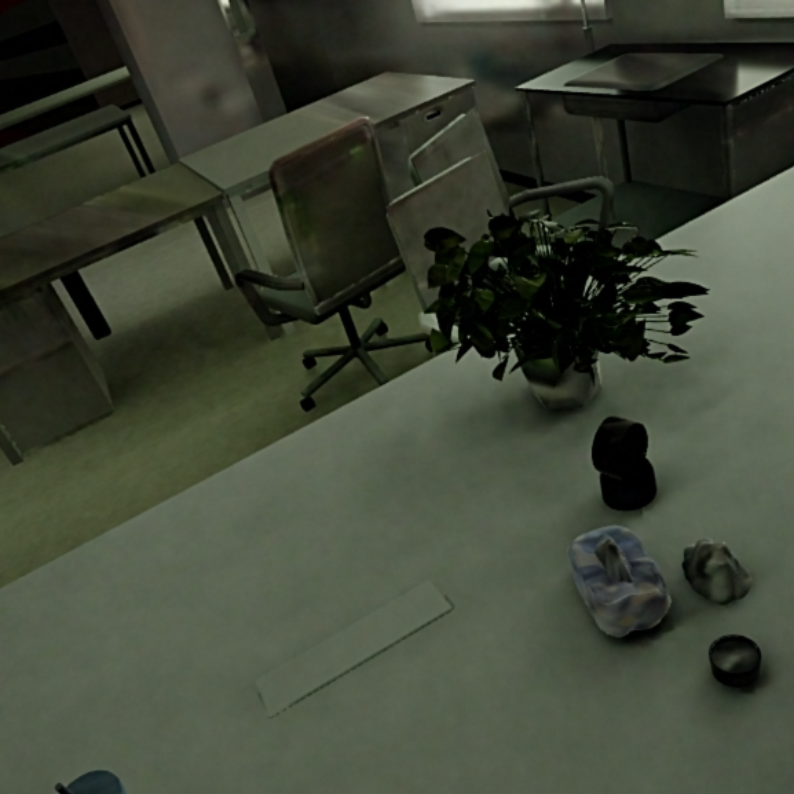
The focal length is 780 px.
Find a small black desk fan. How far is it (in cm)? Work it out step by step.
Location: (621, 461)
Edges: (613, 415), (631, 510)
Span in the image = √((631 - 613)² + (510 - 415)²) = 97 px
Physical span ≈ 14.8 cm
Distance = focal length · physical span / span in the image = 780 · 14.8 / 97 = 119.0 cm
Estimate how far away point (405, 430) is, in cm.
154.1
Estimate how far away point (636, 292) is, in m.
1.22
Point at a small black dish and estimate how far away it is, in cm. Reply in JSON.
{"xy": [739, 657], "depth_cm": 91.6}
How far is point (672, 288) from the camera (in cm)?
126.4
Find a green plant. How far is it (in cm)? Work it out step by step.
Location: (562, 369)
Edges: (439, 294), (689, 329)
Span in the image = √((689 - 439)² + (329 - 294)²) = 252 px
Physical span ≈ 43.2 cm
Distance = focal length · physical span / span in the image = 780 · 43.2 / 252 = 133.7 cm
